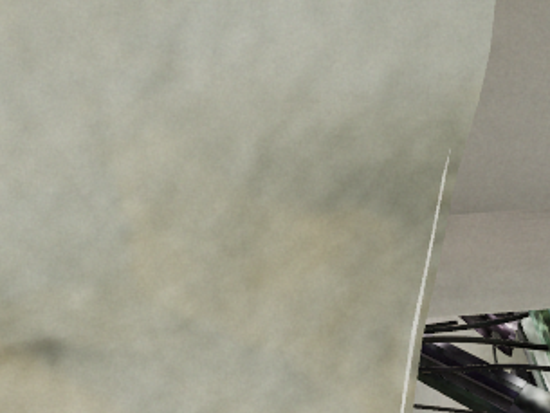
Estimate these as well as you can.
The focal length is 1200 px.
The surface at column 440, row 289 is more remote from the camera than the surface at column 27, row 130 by 62.8 centimetres.
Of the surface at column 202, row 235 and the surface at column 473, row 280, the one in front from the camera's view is the surface at column 202, row 235.
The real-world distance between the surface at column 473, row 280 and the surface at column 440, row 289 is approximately 1.8 centimetres.
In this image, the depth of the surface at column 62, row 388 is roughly 4.6 centimetres.
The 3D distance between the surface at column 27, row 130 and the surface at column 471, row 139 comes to 63.5 centimetres.
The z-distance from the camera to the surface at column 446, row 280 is 66.4 centimetres.
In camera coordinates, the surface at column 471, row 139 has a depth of 66.1 centimetres.
